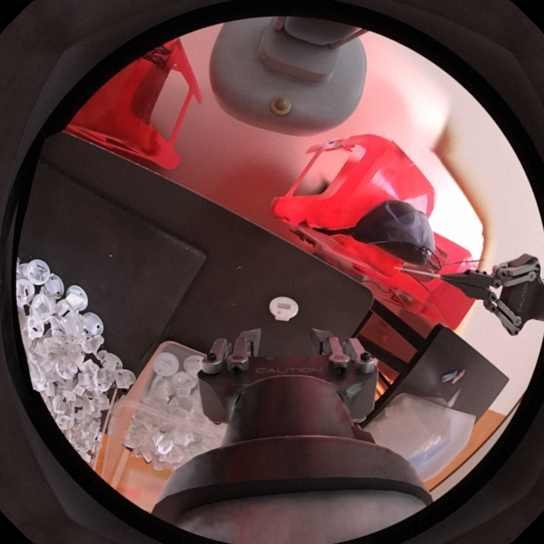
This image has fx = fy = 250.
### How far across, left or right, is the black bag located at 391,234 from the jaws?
right 10.2 inches

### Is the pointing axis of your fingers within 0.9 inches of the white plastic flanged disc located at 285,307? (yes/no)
yes

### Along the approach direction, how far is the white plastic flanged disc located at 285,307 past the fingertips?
~2.8 inches

